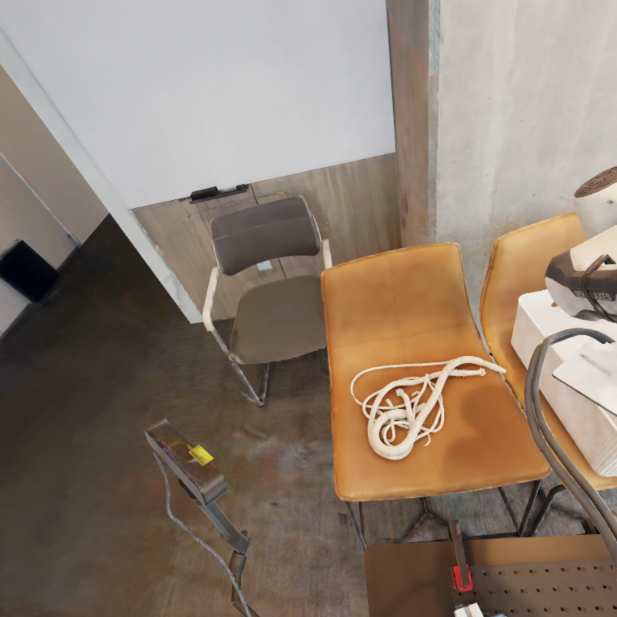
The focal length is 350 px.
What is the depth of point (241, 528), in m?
1.458
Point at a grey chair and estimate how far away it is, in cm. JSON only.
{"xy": [293, 325], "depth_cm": 152.7}
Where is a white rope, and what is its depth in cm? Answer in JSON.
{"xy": [404, 383], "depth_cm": 92.5}
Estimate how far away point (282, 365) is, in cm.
199.1
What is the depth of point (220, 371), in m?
2.075
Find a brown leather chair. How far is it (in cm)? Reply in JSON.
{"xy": [477, 445], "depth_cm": 78.7}
